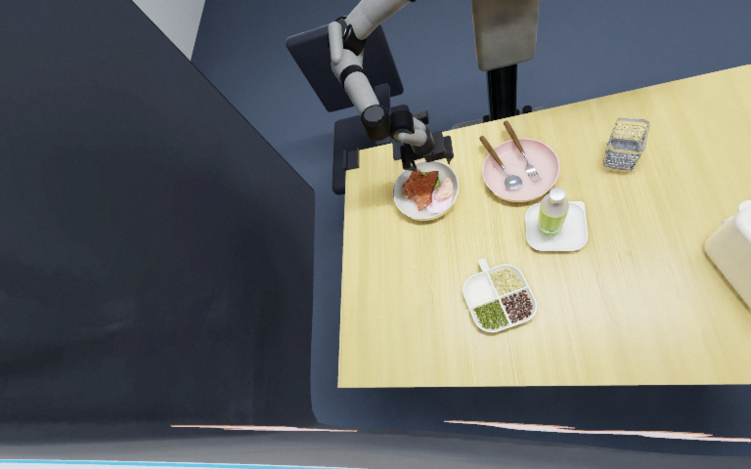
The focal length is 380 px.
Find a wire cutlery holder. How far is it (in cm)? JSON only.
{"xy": [638, 148], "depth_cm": 98.2}
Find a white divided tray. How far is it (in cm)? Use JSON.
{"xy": [480, 292], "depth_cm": 97.7}
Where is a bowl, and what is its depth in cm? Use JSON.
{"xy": [450, 173], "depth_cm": 112.3}
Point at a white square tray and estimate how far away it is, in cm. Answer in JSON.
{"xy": [576, 234], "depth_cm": 95.7}
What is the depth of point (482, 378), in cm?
90.3
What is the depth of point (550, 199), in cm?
83.9
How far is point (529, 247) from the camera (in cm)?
98.4
